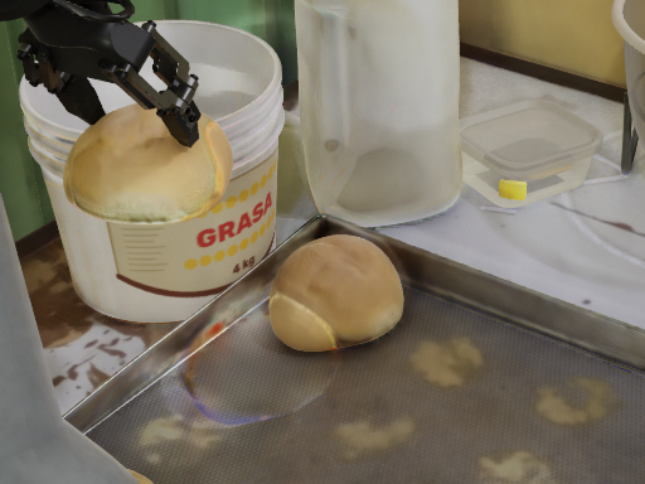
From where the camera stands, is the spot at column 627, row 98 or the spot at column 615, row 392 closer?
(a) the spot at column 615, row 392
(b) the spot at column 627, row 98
a
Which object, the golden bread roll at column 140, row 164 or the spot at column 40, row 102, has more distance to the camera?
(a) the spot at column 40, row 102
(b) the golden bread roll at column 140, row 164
a
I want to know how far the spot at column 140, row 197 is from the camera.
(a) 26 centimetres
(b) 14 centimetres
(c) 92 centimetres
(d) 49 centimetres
c
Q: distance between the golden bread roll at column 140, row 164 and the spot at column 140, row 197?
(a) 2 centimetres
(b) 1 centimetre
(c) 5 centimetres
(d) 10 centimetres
a
